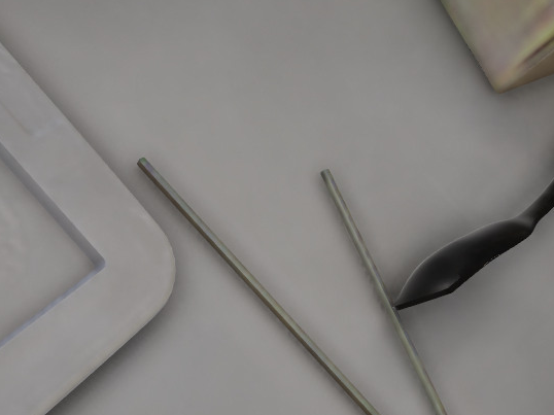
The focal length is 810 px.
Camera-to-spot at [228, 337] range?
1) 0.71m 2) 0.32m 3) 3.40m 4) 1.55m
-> 2
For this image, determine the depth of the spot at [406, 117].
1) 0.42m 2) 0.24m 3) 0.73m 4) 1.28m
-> 1
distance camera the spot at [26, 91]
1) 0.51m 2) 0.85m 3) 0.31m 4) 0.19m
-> 3
